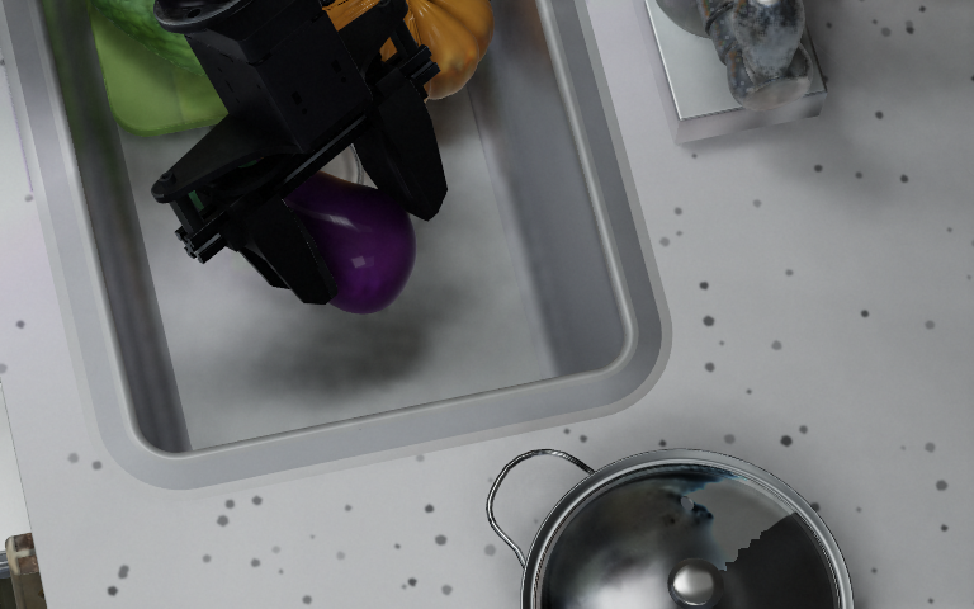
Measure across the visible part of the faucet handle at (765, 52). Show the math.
True span ≈ 2.7 cm
Endpoints: (720, 60), (803, 47)
Apparent span = √((803 − 720)² + (60 − 47)²) = 84 px
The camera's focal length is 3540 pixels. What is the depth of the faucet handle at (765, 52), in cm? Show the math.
Distance = focal length × true span / apparent span = 3540 × 2.7 / 84 = 113.8 cm
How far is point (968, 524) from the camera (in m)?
1.092
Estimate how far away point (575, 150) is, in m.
1.135
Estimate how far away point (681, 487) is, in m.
1.049
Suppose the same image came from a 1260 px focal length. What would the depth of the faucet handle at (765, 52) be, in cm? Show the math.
Distance = focal length × true span / apparent span = 1260 × 2.7 / 84 = 40.5 cm
